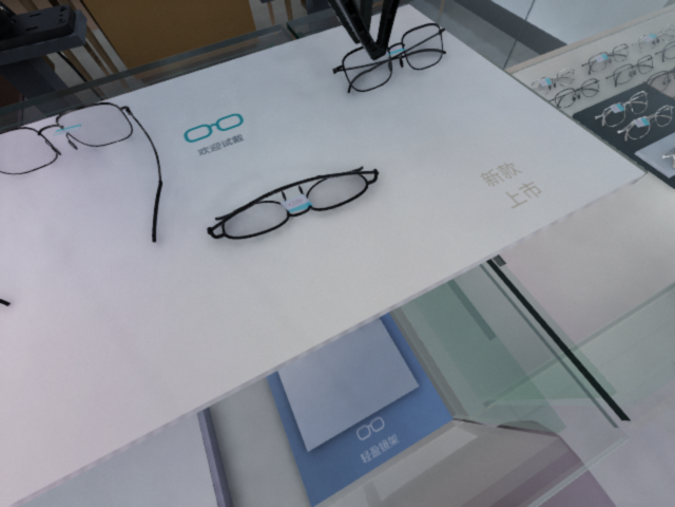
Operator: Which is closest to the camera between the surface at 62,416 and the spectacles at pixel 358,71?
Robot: the surface at 62,416
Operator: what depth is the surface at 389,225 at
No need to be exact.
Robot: 21 cm
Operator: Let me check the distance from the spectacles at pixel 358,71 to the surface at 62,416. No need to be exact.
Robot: 35 cm
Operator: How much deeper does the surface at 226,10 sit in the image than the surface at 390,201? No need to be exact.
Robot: 135 cm
